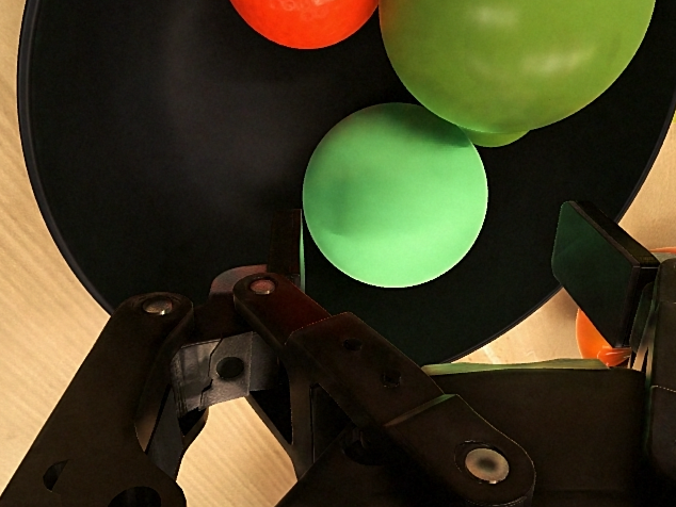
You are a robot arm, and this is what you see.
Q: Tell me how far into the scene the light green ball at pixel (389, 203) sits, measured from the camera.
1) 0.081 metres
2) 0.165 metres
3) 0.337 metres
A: 2) 0.165 metres
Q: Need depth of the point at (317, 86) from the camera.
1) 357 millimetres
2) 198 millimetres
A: 2) 198 millimetres
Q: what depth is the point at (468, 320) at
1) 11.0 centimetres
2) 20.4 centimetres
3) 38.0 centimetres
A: 2) 20.4 centimetres
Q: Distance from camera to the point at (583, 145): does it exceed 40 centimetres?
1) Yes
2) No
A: 2) No
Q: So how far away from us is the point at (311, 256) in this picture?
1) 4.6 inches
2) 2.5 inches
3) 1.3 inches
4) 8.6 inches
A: 4) 8.6 inches
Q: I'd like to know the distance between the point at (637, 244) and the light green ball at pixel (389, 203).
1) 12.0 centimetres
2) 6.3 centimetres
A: 2) 6.3 centimetres
